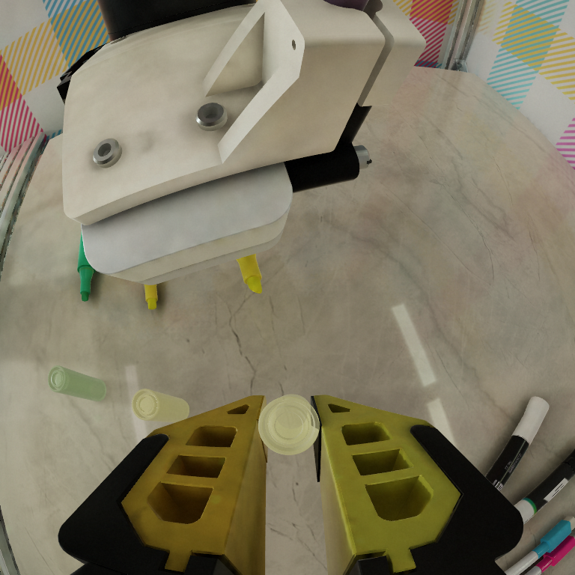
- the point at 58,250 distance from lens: 20.7 cm
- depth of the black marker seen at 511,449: 12.5 cm
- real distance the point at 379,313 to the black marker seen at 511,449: 12.4 cm
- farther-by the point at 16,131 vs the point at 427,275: 10.1 cm
